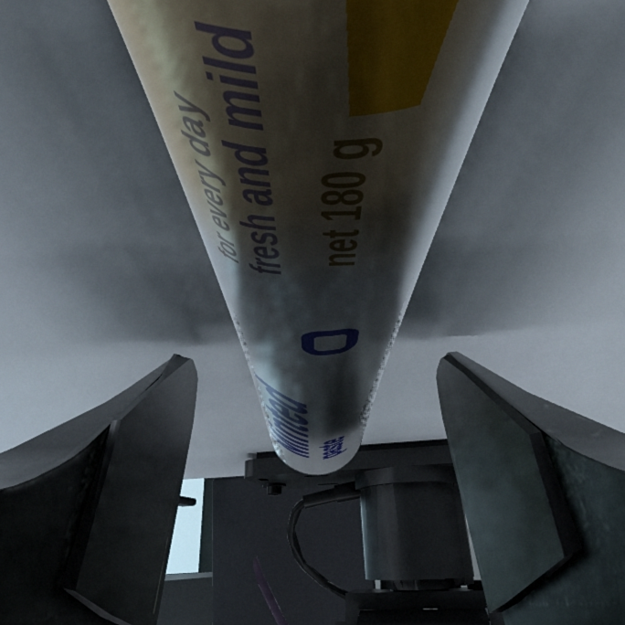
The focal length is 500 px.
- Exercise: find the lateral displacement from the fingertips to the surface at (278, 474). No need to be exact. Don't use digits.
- left by two centimetres
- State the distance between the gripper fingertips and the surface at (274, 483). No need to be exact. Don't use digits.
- twenty-one centimetres
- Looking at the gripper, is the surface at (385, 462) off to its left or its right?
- right
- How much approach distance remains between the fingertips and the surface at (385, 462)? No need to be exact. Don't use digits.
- three centimetres
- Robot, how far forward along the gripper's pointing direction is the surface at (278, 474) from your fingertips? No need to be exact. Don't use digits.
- three centimetres
